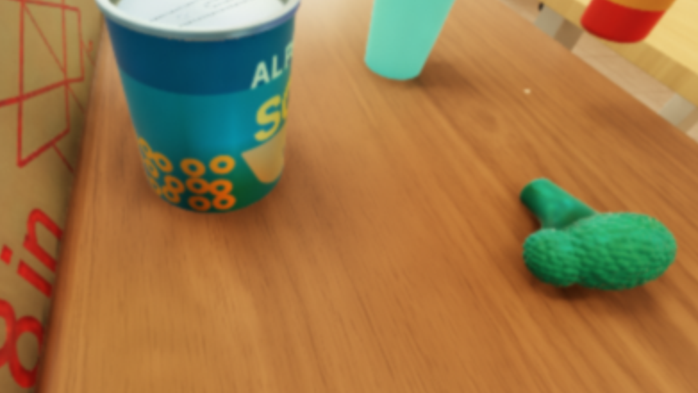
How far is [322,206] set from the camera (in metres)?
0.171

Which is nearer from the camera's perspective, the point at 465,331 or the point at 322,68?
the point at 465,331

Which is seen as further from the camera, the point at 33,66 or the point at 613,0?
the point at 613,0

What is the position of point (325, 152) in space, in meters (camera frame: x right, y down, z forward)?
(-0.014, -0.022, 0.195)

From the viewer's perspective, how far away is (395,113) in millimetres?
229

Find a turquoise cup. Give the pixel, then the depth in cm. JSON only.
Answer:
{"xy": [397, 25], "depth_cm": 22.7}

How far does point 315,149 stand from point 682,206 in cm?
18.1

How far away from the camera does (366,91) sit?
23.9 cm

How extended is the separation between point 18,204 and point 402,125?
0.182 metres

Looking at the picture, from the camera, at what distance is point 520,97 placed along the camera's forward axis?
0.869ft

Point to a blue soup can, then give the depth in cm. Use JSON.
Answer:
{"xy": [236, 111], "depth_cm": 12.3}

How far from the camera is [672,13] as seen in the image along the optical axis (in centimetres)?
42.9

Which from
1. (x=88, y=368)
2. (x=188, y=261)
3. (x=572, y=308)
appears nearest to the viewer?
(x=88, y=368)

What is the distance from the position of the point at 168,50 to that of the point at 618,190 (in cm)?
21.9

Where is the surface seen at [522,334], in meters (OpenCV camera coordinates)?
(0.058, 0.049, 0.151)

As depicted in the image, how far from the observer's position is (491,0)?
375 mm

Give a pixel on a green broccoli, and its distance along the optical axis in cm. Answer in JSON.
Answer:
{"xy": [606, 245], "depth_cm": 15.2}

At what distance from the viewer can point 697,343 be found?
6.50 inches

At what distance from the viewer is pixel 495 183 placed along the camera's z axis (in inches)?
8.04
